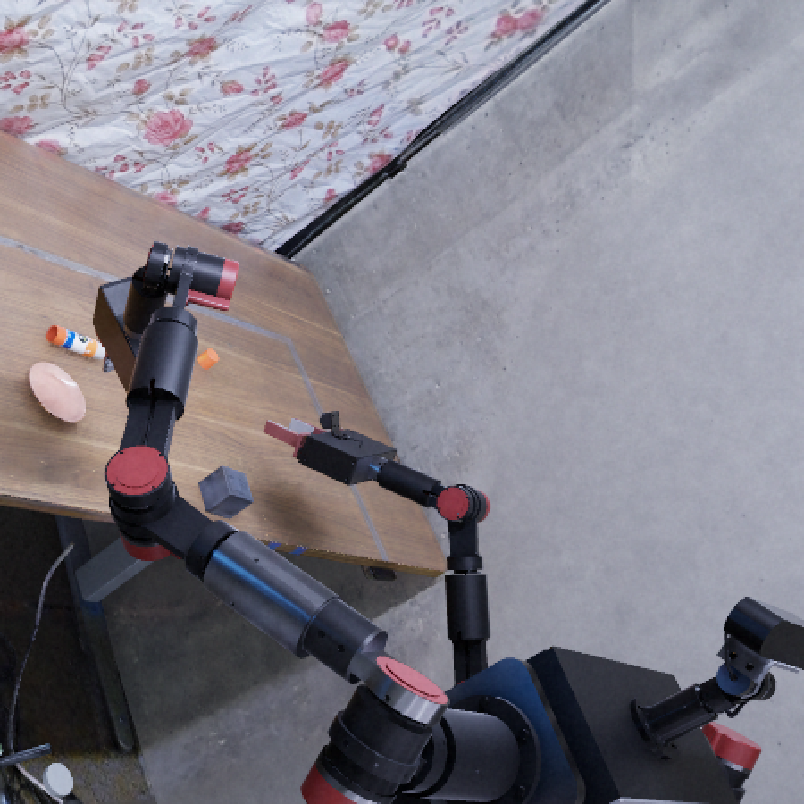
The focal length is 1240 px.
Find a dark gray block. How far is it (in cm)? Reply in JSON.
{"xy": [220, 485], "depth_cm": 182.5}
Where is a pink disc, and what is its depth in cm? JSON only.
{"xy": [52, 386], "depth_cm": 172.5}
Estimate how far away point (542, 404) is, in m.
2.278
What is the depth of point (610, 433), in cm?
218.1
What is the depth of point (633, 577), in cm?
210.0
